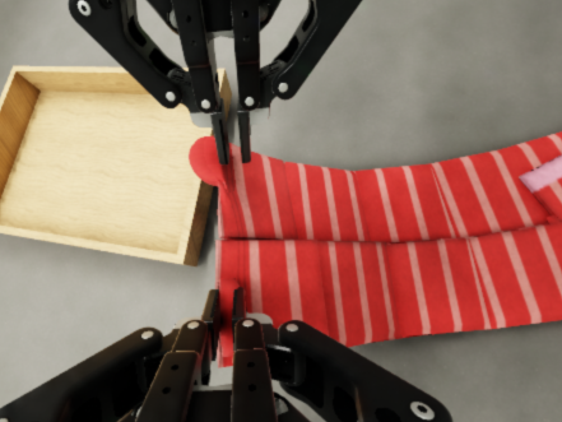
How far back from the lens is point 168,225? In mm, please. Return JSON.
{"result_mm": 268}
Camera distance of point 465,343? In mm, please. Return JSON.
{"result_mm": 243}
Distance from point 488,378 to point 303,250? In mm, please. Return JSON.
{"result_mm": 195}
i need the depth for point 303,250
In mm, please. Return JSON.
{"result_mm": 186}
What is the distance between the camera and point 167,297? In mm, please. Return JSON.
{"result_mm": 251}
Can you measure point 465,343 to point 168,225? In mm, please. Return JSON.
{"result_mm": 298}
